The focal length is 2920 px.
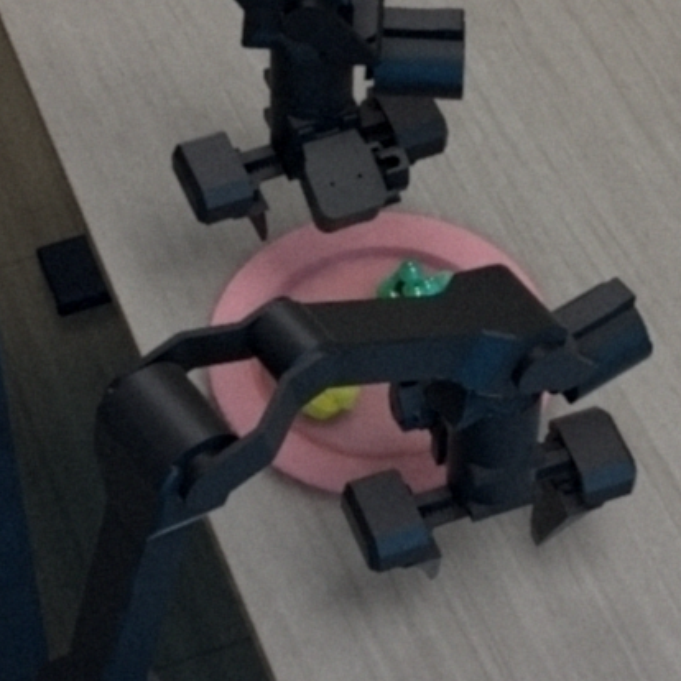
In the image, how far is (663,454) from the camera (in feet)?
6.693

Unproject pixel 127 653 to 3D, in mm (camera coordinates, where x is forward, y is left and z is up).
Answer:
(1708, 124, -183)

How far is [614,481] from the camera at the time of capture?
188.8 centimetres

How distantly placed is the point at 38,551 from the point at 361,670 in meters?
0.890

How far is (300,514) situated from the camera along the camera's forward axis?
2.012 metres

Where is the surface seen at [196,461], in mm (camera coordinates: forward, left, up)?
(1577, 78, -65)

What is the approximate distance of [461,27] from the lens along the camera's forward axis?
1904mm

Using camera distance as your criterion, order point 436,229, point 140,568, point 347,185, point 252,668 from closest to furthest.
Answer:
point 140,568
point 347,185
point 436,229
point 252,668

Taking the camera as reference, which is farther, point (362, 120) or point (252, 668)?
point (252, 668)

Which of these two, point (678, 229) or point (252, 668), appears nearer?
point (678, 229)

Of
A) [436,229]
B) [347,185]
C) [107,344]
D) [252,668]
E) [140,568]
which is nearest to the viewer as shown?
[140,568]

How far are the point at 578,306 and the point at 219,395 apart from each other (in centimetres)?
34.0

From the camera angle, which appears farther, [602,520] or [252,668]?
[252,668]

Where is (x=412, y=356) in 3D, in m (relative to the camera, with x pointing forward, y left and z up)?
(1.670, -0.041, -0.009)

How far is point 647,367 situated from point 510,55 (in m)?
0.309

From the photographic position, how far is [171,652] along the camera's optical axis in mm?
2714

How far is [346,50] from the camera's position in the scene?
1.882 metres

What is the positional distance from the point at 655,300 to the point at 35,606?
25.87 inches

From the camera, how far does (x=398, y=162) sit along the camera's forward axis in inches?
77.32

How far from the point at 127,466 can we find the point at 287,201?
60.4cm

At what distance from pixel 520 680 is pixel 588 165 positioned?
0.444 meters

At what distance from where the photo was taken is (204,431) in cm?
157.5

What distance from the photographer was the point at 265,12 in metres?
1.867
